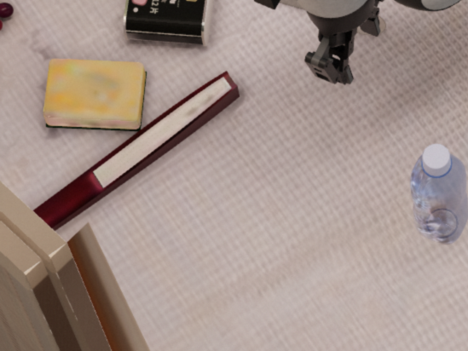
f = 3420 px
[request] how big is the yellow sponge lengthwise
Give it in m.
[reply] approx. 0.11 meters
[request] How far off is the yellow sponge from whoever took this picture, in m?
[reply] approx. 3.85 meters
[request] I'm curious how wide the yellow sponge is. Give it in m.
[reply] approx. 0.08 meters
